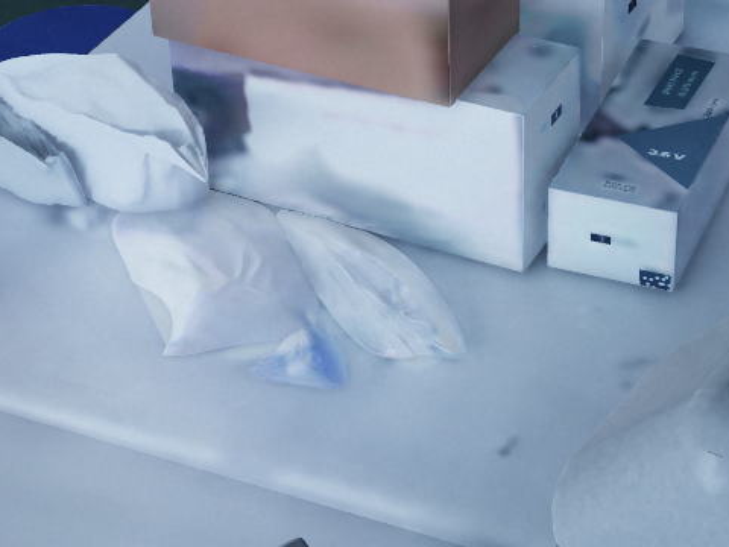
Query: Checking: how far is the plastic bag @ column 201, row 262 from my camera right now? Give it in cm. Tell me briefly.
Result: Estimated at 211 cm.
Query: Taking 300 cm as the threshold, is the spot at column 608, row 256 beyond it from the camera? (yes/no)
Result: no
Query: Please determine how far apart the plastic bag @ column 201, row 262 and the white bag @ column 146, row 126 are. Give it in cm. Tell me briefly.
Result: 14 cm or so.
Query: How far is the white box @ column 600, row 227 located from the blue plastic packaging @ column 315, row 363? Give it in cm. Tell me briefly.
Result: Somewhere around 31 cm.
Query: Measure the straight-line distance from the spot at column 667, row 233 to the spot at column 643, row 17. Give it in cm. Tell me briefly.
Result: Straight line: 38 cm.
